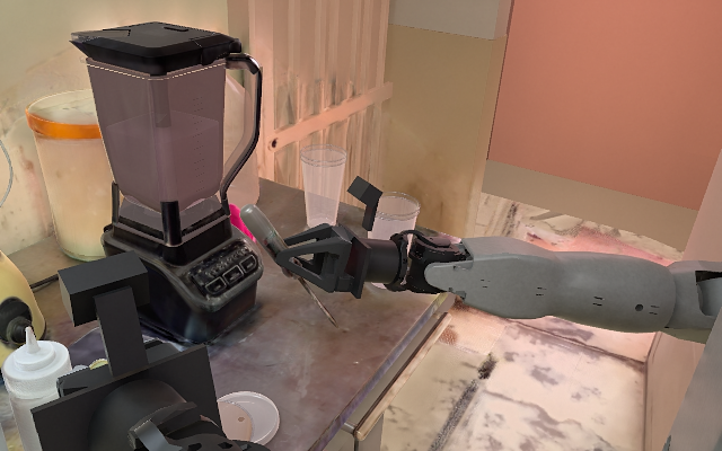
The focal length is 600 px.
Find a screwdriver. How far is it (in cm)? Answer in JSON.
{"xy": [252, 214], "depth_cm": 68.3}
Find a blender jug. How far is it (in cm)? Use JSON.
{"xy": [169, 132], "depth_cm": 79.8}
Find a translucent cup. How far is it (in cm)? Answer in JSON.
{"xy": [385, 206], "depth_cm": 109.5}
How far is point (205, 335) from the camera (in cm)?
92.1
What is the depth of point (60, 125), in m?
0.983
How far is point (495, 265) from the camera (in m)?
0.771
